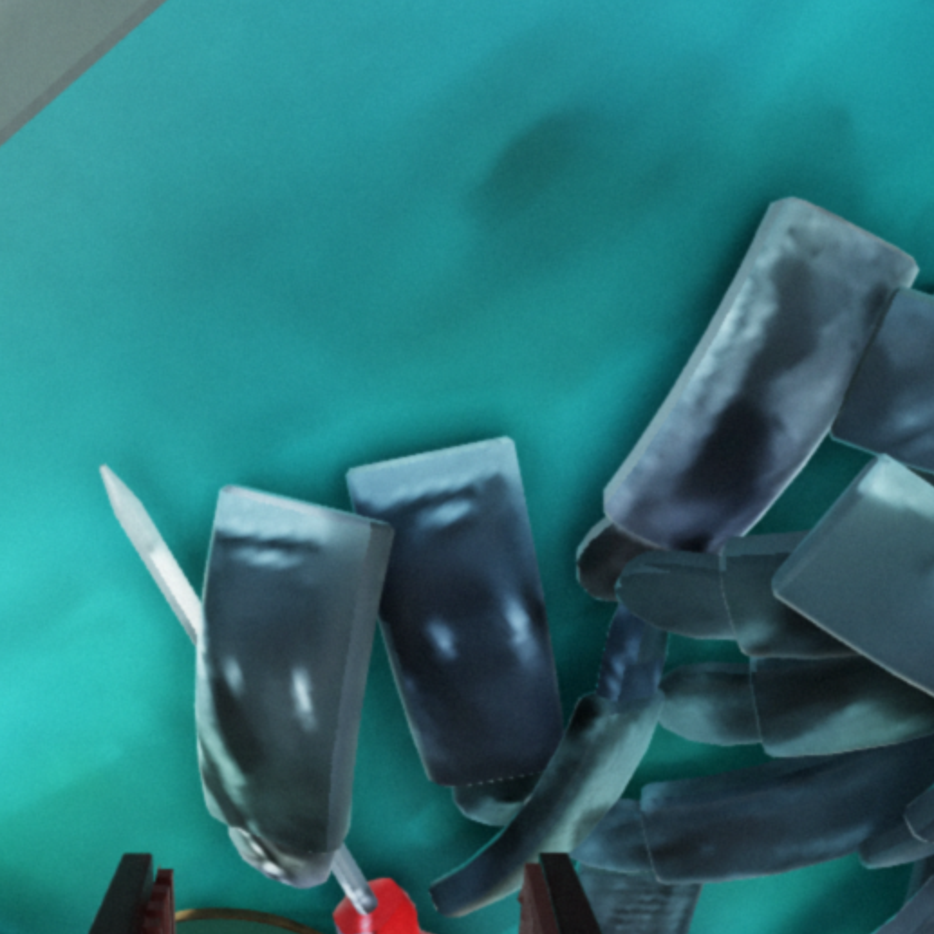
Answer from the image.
Query: The grey headphone component at column 252, row 653 right of the gripper?
Result: No
Query: Estimate the distance between the fingertips and the spot at pixel column 615, row 532.
Result: Approximately 85 mm
Query: Determine the axial distance between the fingertips and the grey headphone component at column 252, row 653.
Result: Approximately 57 mm
